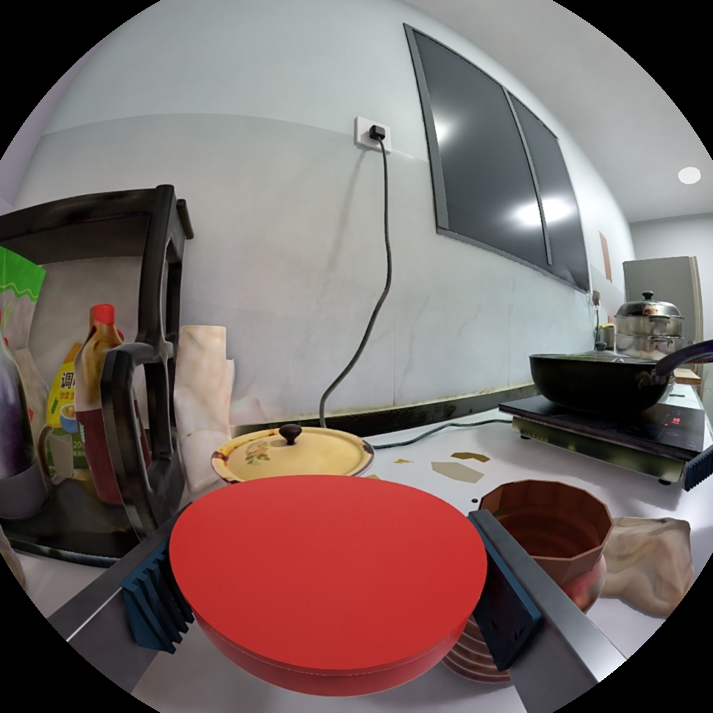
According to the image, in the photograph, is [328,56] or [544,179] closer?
[328,56]

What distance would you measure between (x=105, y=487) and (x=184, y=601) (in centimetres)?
26.0

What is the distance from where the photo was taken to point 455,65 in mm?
620

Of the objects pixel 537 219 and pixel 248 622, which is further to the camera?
pixel 537 219

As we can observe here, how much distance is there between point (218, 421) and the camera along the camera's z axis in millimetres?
331

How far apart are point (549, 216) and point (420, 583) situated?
1.266 metres

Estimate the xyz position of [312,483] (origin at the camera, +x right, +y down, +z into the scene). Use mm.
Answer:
(-15, 42, 85)

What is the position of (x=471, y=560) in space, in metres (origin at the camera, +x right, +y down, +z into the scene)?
(0.024, 0.043, 0.045)

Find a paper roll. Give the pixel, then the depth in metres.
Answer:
[207,387], 0.322 metres

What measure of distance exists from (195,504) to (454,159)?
841mm

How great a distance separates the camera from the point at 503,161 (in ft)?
2.310

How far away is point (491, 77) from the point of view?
721 millimetres

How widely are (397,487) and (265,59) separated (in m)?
0.808

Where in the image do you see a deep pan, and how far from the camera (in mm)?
(649, 385), 240 mm

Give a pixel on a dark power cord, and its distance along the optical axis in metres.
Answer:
[374,131], 0.457 metres

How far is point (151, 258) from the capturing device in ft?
0.694

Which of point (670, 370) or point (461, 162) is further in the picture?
point (461, 162)

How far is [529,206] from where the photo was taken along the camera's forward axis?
766 mm

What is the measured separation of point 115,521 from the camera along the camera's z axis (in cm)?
15.9

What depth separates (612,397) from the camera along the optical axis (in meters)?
0.280
